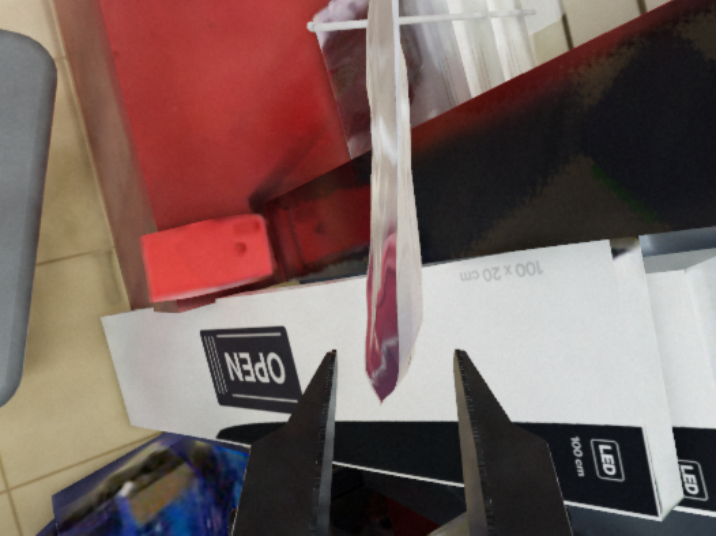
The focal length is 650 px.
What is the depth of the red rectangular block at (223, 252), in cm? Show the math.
Real span ≈ 16.2 cm
Opposite edges: (144, 269), (268, 244)
Span in pixels = √((268 − 144)² + (269 − 244)²) = 126 px
Distance from the camera = focal length × real span / span in pixels = 650 × 16.2 / 126 = 83.6 cm
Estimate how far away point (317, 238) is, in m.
0.790
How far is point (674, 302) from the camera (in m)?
0.496
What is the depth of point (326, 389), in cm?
13.3
